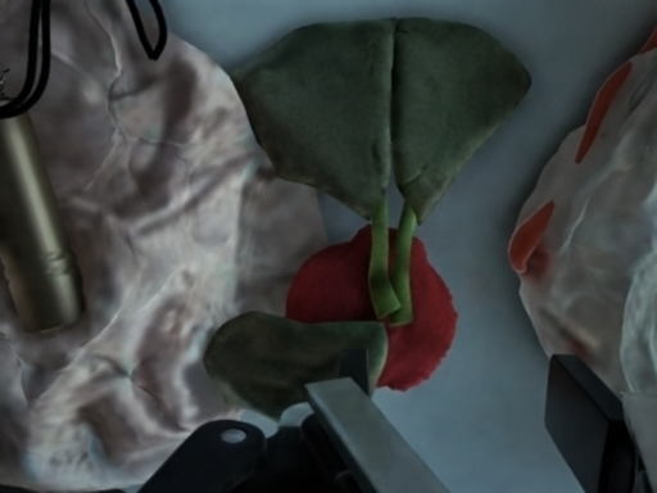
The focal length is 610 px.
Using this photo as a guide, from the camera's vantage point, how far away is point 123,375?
0.26 m

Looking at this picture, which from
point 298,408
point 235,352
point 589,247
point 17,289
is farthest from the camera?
point 589,247

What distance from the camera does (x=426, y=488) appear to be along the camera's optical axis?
0.279ft

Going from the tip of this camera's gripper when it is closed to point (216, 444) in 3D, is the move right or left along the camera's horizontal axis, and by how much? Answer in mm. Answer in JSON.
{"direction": "left", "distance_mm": 55}

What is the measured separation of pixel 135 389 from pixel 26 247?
72 mm

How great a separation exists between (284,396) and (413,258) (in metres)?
0.08

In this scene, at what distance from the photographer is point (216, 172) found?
0.849 ft

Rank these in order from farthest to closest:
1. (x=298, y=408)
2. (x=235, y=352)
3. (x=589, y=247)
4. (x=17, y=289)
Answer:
(x=589, y=247), (x=235, y=352), (x=17, y=289), (x=298, y=408)

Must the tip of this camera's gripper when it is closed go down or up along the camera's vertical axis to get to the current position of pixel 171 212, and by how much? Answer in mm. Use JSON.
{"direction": "up", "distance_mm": 50}

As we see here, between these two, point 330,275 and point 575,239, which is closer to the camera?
point 330,275

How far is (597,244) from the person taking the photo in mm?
280

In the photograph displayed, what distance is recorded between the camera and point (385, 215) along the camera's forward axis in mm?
272

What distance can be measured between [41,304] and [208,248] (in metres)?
0.07

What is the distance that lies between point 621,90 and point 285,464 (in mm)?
243

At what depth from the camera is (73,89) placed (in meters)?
0.24

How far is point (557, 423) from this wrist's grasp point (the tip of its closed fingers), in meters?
0.03

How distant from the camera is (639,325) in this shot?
0.30m

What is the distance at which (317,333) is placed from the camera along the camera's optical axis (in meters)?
0.24

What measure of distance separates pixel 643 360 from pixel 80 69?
0.977ft

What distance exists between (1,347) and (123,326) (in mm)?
50

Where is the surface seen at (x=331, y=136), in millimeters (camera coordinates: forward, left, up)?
(260, -1, 46)

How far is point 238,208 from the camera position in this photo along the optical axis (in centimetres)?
27.0

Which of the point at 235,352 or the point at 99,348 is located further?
the point at 235,352

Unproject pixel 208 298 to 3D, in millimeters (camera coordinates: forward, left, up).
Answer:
(272, 53, -23)

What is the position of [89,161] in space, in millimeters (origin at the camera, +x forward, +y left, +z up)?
(249, 97, 35)

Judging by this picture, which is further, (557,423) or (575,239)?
(575,239)

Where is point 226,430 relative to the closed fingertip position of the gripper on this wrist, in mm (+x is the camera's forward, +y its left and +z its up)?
(-51, 54, 2)
